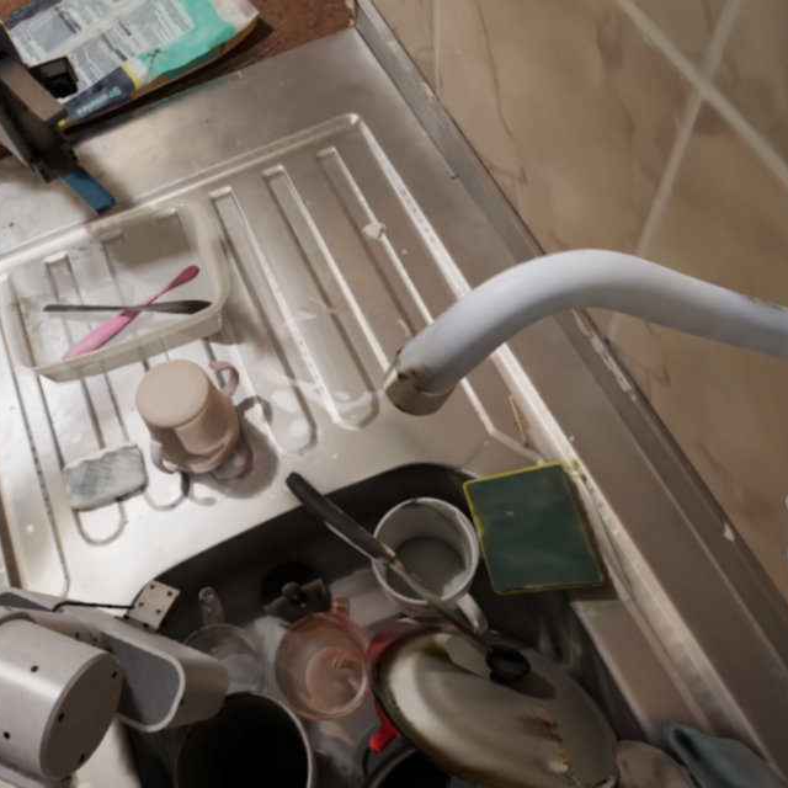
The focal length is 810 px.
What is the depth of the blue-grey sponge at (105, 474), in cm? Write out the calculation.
True size ~ 7.4 cm
Edges: (66, 489), (141, 461)
Size in pixels = sqrt((141 - 66)**2 + (489 - 461)**2) = 80 px
Depth = focal length * true size / size in pixels = 810 * 7.4 / 80 = 74.9 cm
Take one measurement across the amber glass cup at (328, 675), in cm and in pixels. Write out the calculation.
True size ~ 8.9 cm
Edges: (300, 619), (349, 715)
Size in pixels = sqrt((349 - 300)**2 + (715 - 619)**2) = 108 px
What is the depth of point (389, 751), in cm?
73.3
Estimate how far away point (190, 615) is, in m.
0.79
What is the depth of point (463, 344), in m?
0.27
